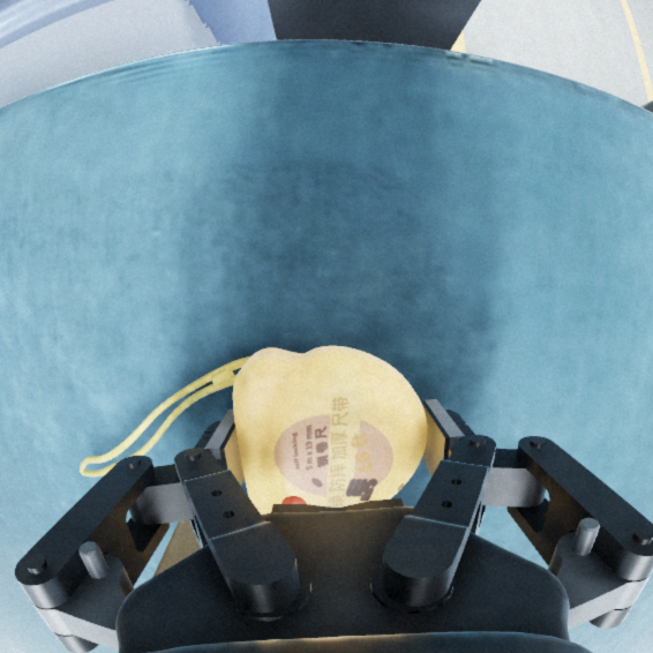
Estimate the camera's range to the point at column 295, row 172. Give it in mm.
148 mm
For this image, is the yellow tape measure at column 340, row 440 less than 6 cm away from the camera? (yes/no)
no
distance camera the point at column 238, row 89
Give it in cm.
14.2 cm
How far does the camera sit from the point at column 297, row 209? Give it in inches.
5.9 in
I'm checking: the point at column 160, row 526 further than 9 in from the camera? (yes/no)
no
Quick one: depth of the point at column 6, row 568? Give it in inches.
7.6 in
